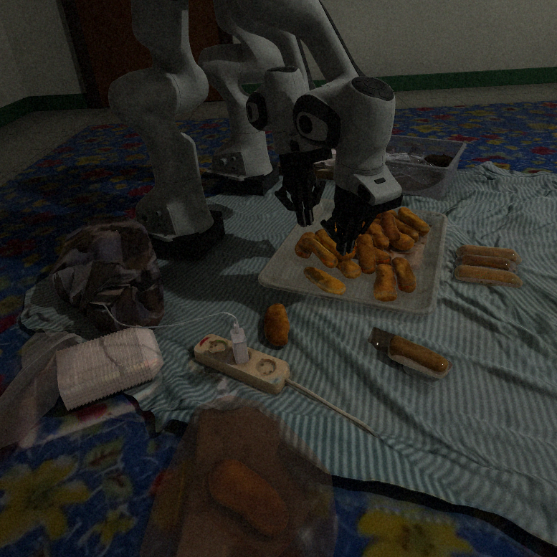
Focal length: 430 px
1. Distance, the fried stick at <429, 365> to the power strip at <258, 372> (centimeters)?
Approximately 28.5 centimeters.
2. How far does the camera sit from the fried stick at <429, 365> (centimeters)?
Depth: 72.6 centimeters.
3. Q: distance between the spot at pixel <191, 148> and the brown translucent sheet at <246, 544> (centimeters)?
Roughly 79.6 centimeters in a straight line.
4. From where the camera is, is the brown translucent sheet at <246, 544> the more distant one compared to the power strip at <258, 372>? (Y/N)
N
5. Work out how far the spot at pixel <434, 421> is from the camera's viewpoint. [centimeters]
Depth: 66.4 centimeters.
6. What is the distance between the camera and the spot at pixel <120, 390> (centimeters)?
About 74.8 centimeters.
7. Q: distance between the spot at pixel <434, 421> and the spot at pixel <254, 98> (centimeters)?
~73.3 centimeters
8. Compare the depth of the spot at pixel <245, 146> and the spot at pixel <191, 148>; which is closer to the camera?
Should be the spot at pixel <191, 148>.
